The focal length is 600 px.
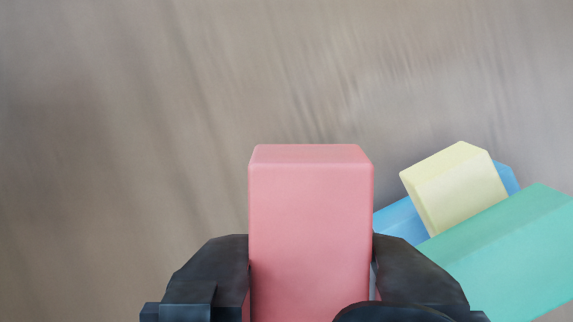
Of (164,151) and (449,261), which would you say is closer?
(449,261)

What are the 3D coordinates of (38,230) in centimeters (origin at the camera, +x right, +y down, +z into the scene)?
(-11.4, 3.2, 27.5)

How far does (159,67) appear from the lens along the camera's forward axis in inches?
10.40

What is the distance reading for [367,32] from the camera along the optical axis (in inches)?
10.39

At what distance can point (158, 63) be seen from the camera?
0.866 ft

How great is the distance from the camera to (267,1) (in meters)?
0.261

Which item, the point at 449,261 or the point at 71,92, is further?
the point at 71,92

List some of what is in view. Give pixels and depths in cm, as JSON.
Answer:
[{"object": "yellow block", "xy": [452, 179], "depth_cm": 21.5}]

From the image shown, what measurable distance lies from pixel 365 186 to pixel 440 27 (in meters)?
0.150

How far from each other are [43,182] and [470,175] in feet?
0.606

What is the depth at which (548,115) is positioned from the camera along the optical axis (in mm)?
271

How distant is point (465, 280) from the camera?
18.9 centimetres

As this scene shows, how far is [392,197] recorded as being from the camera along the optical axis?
276mm

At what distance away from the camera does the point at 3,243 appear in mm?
275

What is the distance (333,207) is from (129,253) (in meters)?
0.164

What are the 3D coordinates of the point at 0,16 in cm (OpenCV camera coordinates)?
(-12.4, -6.3, 25.9)

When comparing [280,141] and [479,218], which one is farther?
[280,141]

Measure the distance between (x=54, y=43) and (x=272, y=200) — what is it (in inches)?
6.61
